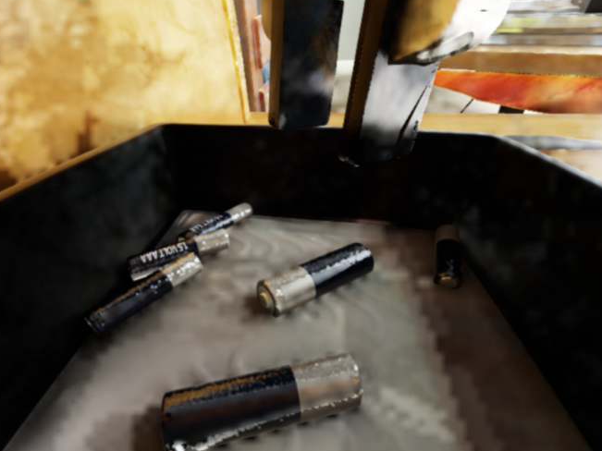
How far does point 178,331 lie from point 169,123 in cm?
10.7

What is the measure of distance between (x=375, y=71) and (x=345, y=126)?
0.54 inches

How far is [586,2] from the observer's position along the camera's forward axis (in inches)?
20.03

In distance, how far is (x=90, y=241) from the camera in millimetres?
96

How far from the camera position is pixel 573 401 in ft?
0.294

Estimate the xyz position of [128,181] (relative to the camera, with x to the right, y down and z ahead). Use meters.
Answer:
(-0.073, -0.018, 0.117)

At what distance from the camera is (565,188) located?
0.353ft

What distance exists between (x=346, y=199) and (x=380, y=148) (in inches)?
3.39

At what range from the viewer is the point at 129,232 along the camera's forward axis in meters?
0.118

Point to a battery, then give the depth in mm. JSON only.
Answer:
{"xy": [290, 282], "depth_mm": 104}

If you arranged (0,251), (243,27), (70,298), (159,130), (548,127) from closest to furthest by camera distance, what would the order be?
(0,251)
(70,298)
(159,130)
(548,127)
(243,27)

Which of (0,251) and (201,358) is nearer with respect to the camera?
(0,251)

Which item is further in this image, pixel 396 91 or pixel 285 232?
pixel 285 232

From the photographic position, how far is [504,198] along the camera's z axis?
0.133 meters

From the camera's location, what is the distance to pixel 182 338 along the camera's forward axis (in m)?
0.093

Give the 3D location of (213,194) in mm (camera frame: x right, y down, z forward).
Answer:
(-52, -18, 165)

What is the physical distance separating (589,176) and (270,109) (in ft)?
0.341

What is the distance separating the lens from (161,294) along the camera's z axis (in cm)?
10.5
